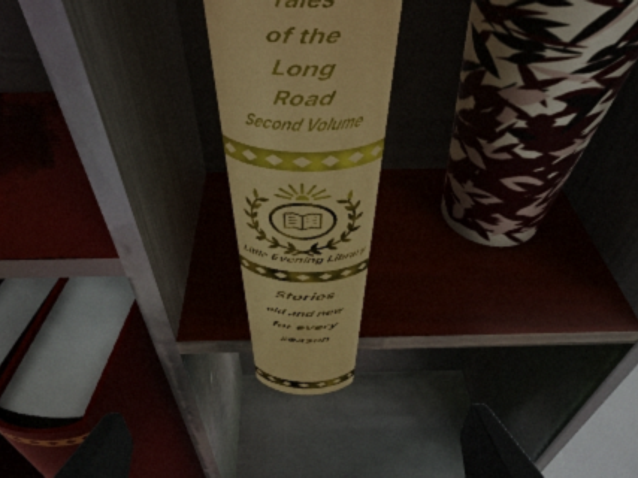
<question>The cream book at column 277, row 72 is how far from the camera (inches)? Roughly is fine.</question>
<answer>5 inches</answer>
<question>Please tell me the depth of the point at column 144, row 345 as seen from the camera. In inches, please. Roughly is fine.</question>
<answer>12 inches</answer>
<question>Given the point at column 526, row 130 and the point at column 335, row 212, return the one closer to the camera.</question>
<answer>the point at column 335, row 212</answer>
<question>What's the camera's distance to the point at column 310, row 384 (inches)? Roughly is fine.</question>
<answer>9 inches</answer>
<question>Which one's nearer, the point at column 44, row 393 or the point at column 552, row 47?</question>
<answer>the point at column 552, row 47</answer>
<question>Does the point at column 501, row 142 sit beyond the 4 inches mark from the camera? Reply YES or NO.</question>
<answer>YES</answer>
<question>What distance is there between the cream book at column 277, row 72 and the point at column 526, row 130 (inches)? Roughly is fine.</question>
<answer>6 inches</answer>
